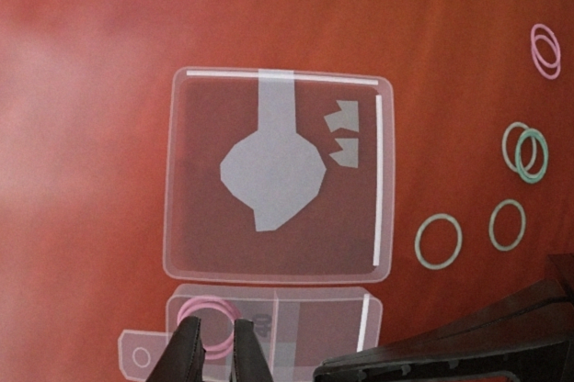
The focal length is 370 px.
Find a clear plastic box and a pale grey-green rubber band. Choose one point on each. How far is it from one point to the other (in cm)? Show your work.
Clear plastic box: pixel (292, 198), depth ≈ 11.5 cm
Pale grey-green rubber band: pixel (440, 215), depth ≈ 11.4 cm
Gap across the image ≈ 5.5 cm
Depth gap = 11.5 - 11.4 = 0.1 cm
Total distance = √(gap across the image² + depth gap²) = √(5.5² + 0.1²) = 5.5 cm
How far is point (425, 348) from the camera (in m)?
0.076
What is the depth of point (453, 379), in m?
0.063
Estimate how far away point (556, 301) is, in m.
0.060
